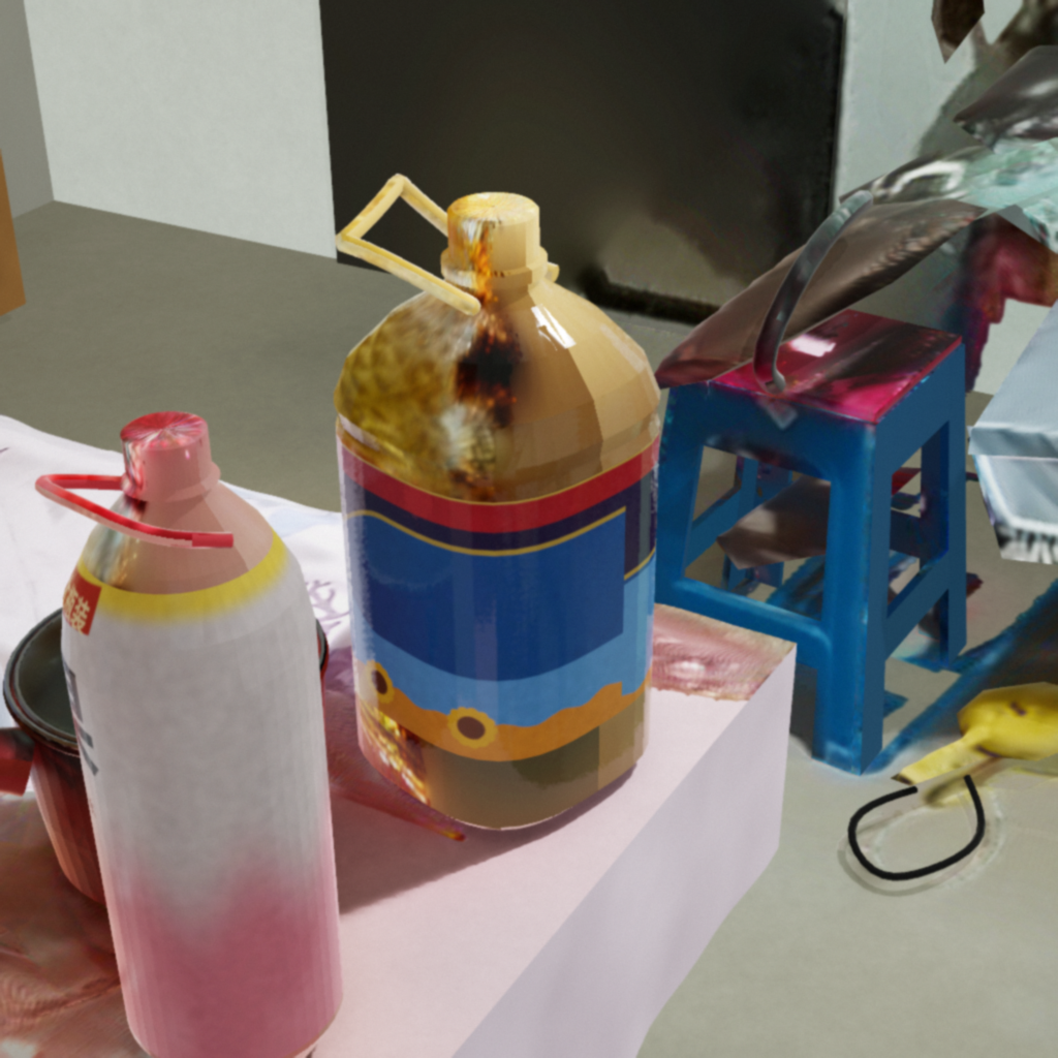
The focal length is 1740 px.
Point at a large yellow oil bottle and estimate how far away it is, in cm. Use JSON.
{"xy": [462, 691], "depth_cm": 90.3}
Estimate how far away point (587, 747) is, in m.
0.947
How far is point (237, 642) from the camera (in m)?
0.681
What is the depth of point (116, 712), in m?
0.689
